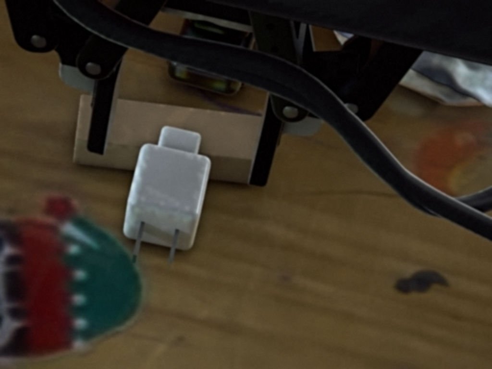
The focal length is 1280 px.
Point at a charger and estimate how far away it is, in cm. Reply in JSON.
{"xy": [168, 169], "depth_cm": 46.0}
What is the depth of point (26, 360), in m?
0.432
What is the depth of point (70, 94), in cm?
51.5
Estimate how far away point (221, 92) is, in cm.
52.2
